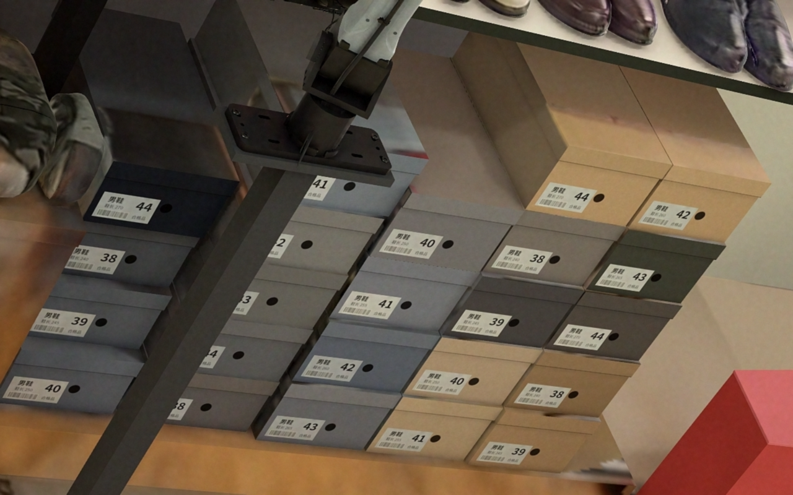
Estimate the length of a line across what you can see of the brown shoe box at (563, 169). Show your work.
True size ≈ 32.7 cm
Edge pixels: (463, 82), (626, 224)
Size in the image = √((626 − 463)² + (224 − 82)²) = 216 px
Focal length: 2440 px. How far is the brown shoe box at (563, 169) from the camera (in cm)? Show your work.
Distance from the camera = focal length × true size ÷ size in the image = 2440 × 32.7 ÷ 216 = 369.4 cm
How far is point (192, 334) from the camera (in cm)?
292.5
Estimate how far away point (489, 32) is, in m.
3.212
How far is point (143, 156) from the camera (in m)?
3.235
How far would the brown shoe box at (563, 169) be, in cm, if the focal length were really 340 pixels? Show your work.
Distance from the camera = focal length × true size ÷ size in the image = 340 × 32.7 ÷ 216 = 51.5 cm
